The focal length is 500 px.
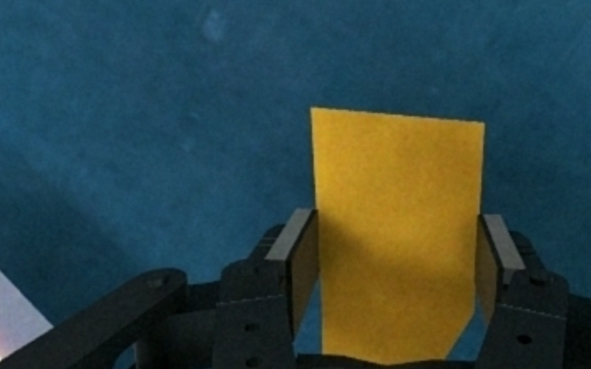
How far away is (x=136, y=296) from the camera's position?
0.111 m

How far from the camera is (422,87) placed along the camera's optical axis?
25.7 cm

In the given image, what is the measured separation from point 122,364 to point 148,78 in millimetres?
183

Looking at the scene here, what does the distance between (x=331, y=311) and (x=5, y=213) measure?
9.86 inches

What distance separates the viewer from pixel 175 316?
11.3 cm

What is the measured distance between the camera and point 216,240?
31.1 centimetres

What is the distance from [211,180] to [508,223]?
0.562 ft

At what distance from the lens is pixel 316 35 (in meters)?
0.262

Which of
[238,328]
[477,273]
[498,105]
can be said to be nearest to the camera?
[238,328]

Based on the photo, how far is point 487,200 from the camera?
0.267 metres

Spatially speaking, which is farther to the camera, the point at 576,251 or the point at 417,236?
the point at 576,251

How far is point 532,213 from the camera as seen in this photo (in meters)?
0.264

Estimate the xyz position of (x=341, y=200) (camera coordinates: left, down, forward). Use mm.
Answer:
(-14, 5, 152)

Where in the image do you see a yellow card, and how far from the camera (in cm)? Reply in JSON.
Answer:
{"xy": [415, 253], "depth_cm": 15.2}

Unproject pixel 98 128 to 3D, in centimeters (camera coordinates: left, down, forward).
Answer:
(10.9, -3.3, 30.6)

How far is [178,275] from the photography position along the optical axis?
11.8cm

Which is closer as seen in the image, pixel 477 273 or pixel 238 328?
pixel 238 328

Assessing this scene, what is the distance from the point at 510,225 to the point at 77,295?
26.5 cm
